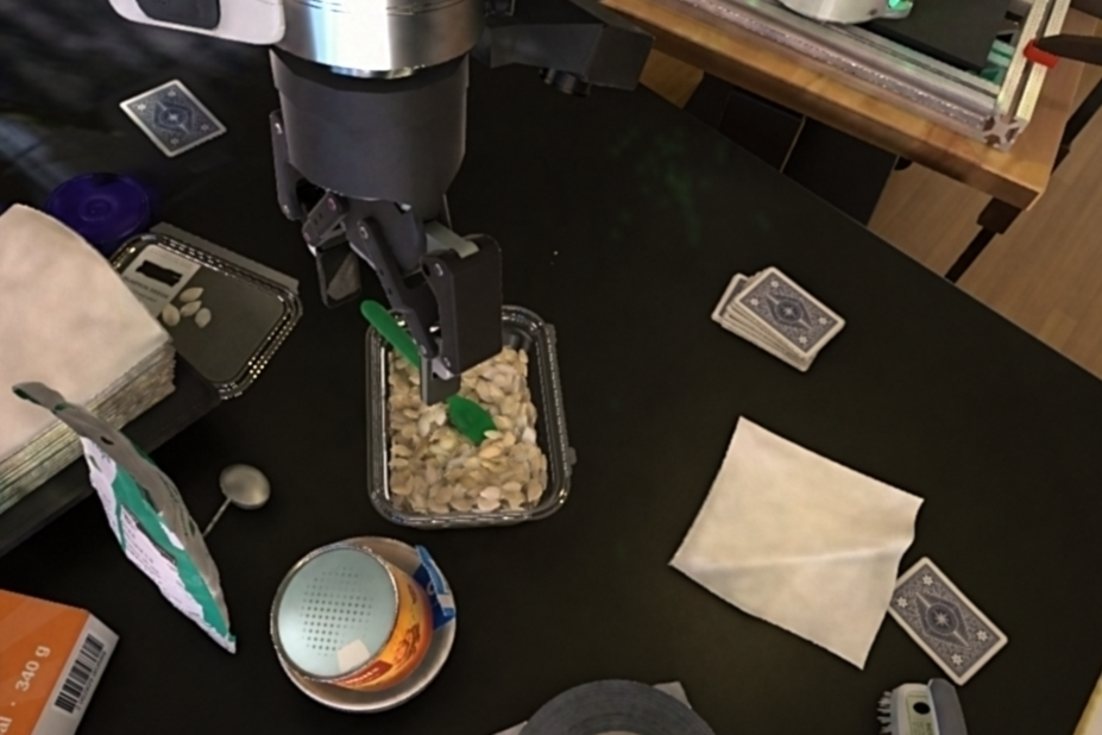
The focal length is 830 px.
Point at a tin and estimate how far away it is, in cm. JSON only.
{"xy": [321, 613], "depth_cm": 51.3}
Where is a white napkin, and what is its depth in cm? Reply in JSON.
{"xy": [812, 529], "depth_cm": 67.5}
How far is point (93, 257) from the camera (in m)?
0.606
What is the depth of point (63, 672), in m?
0.518
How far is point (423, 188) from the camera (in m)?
0.338
